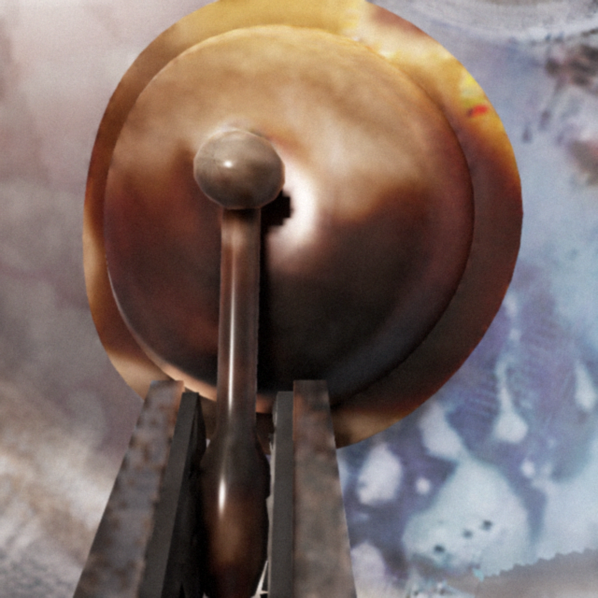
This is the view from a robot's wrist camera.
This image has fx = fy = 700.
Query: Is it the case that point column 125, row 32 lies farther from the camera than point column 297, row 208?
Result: Yes.
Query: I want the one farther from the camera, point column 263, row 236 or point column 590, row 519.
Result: Point column 590, row 519.
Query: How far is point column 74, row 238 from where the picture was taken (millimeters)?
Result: 182 mm.
